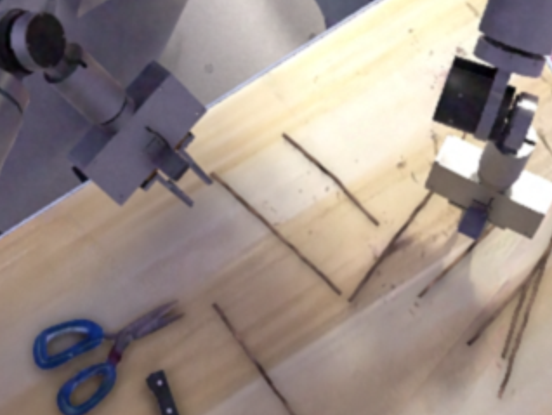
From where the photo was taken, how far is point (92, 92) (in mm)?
1975

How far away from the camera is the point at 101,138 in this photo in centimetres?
203.0

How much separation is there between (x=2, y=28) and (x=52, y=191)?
676mm

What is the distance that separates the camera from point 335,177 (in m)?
2.32

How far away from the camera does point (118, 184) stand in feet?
6.73

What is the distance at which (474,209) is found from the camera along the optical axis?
223.1 centimetres

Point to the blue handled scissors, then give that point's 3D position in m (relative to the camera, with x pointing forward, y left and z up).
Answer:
[47, 334], at (2.230, 0.276, -0.153)

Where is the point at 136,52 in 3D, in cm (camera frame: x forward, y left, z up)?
(237.9, 17.9, 19.8)

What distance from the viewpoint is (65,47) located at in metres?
1.96

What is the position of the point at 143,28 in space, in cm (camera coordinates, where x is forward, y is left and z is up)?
(224.2, 16.1, 21.6)

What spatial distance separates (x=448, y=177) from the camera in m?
2.20

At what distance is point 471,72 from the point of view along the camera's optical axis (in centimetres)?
205.0
